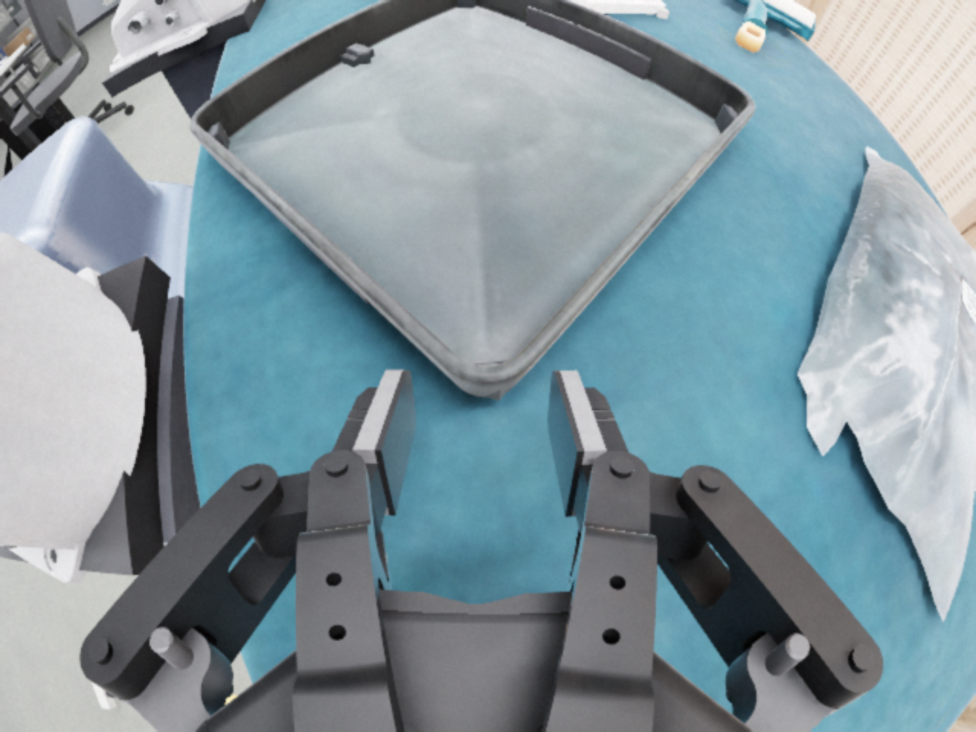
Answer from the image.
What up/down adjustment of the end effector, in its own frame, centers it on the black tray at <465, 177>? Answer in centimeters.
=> The TCP, moving up or down in the tool frame to center on the black tray, needs to go 5.1 cm up.
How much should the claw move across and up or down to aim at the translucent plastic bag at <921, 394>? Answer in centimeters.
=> Aligning the claw with the translucent plastic bag in the gripper frame takes 24.0 cm to the right and 1.5 cm down.
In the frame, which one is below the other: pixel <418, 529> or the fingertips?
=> Pixel <418, 529> appears below the fingertips in the frame.
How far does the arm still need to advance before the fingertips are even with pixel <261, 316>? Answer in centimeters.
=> The forward offset of pixel <261, 316> from the gripper's fingertips along the gripper's pointing direction is 8.3 cm.
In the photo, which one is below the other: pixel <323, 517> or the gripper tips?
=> Pixel <323, 517> appears below the gripper tips in the photo.
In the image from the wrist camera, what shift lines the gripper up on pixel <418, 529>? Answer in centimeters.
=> In the plane normal to the approach direction, the tool must move to align with pixel <418, 529> by 2.7 cm to the left and 7.1 cm down.
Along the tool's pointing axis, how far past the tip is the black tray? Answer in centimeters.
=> In the gripper's forward direction, the gap from the tips to the black tray measures 14.4 cm.
